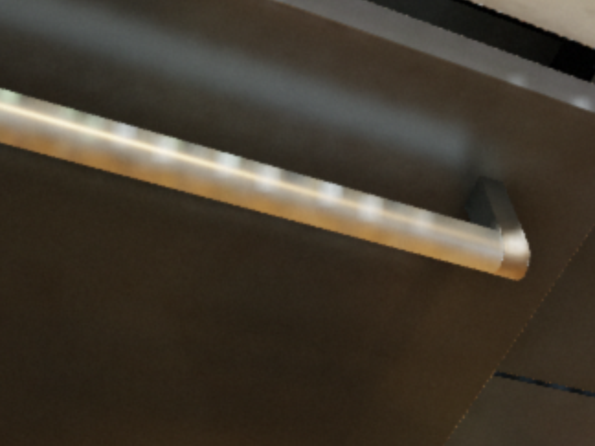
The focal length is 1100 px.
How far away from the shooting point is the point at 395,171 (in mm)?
325

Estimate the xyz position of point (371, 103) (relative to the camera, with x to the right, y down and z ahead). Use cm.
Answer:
(2.1, -3.4, 31.0)

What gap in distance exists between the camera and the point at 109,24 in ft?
0.95

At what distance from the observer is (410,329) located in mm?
366

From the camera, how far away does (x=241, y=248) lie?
1.111 ft

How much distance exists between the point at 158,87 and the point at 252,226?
5.4 centimetres

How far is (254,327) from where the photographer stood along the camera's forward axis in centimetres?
35.9

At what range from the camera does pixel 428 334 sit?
0.37m

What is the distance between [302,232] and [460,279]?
0.06 metres

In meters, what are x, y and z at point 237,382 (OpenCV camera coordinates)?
(-0.020, 0.054, 0.374)

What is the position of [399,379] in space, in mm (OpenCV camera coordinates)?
(35, 54, 380)

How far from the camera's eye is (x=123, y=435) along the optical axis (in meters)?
0.39

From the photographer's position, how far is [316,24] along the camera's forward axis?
29.4cm

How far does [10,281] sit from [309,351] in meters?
0.10

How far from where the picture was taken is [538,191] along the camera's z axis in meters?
0.33
